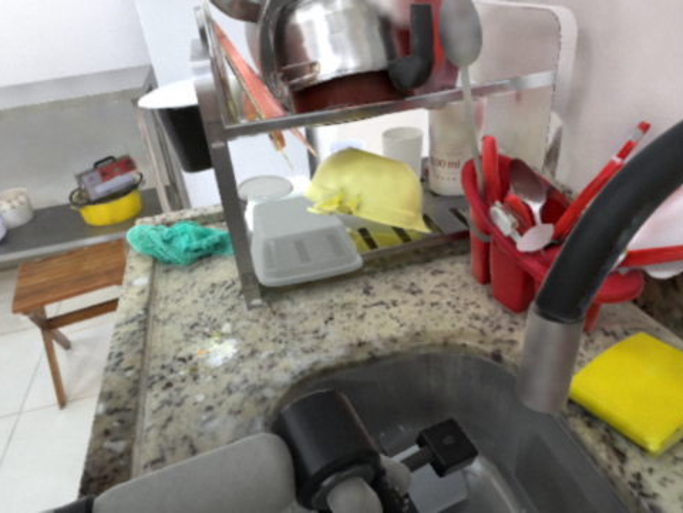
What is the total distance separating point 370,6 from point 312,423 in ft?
1.340

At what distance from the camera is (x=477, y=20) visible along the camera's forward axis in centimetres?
44.4

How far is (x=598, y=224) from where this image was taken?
204mm

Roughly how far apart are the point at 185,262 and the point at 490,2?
0.558 m

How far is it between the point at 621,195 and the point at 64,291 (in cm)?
170.1

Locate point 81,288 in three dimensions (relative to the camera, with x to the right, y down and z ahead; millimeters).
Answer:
(-864, 106, 1554)

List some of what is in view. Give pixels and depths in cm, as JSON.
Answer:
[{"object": "wooden stool", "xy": [100, 265], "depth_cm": 166.8}, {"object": "red cutlery", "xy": [517, 208], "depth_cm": 47.3}, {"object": "spoon", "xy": [538, 240], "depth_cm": 47.8}, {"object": "yellow bowl-shaped container", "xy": [342, 177], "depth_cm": 61.9}, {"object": "yellow sponge", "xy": [625, 391], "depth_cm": 43.1}, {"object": "clear plastic box", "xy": [302, 237], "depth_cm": 54.9}]

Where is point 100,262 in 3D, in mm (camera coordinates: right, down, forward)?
(-868, 23, 1685)

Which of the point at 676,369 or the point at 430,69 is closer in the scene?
the point at 676,369

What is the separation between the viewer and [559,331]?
21.8 cm

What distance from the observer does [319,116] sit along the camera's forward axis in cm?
51.5

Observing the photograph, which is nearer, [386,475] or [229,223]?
[386,475]

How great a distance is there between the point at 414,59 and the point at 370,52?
46 millimetres

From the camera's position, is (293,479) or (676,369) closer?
(293,479)

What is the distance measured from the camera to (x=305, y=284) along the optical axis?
0.633 m

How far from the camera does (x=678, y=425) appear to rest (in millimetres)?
399

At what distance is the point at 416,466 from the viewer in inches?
17.66

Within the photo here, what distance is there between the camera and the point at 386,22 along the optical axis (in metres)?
0.504
